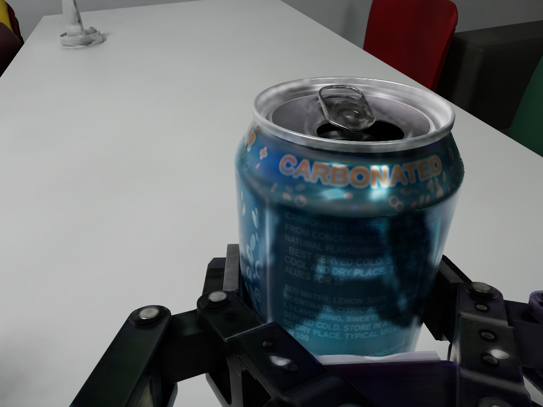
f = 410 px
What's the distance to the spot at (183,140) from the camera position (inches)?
About 22.9 inches.
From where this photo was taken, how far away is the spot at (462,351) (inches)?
About 3.5 inches.
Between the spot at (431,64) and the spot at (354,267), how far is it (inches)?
About 47.1 inches.
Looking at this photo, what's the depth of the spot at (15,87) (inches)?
About 30.9 inches.
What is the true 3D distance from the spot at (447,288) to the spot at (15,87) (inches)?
About 35.1 inches.
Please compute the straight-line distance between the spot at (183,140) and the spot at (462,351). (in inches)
About 21.0 inches.
